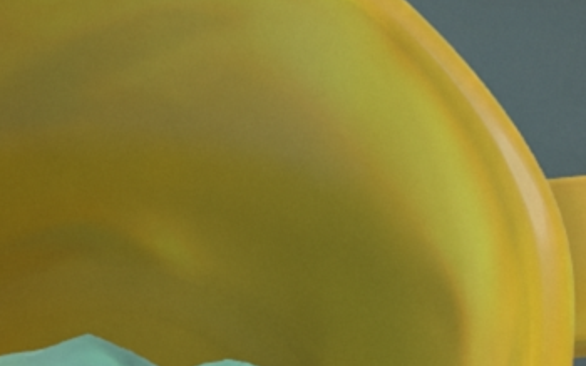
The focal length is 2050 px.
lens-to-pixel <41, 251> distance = 375 mm
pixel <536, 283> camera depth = 263 mm
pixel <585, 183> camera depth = 276 mm
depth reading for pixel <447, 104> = 275 mm
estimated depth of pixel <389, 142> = 298 mm
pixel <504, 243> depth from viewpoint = 271 mm
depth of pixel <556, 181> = 275 mm
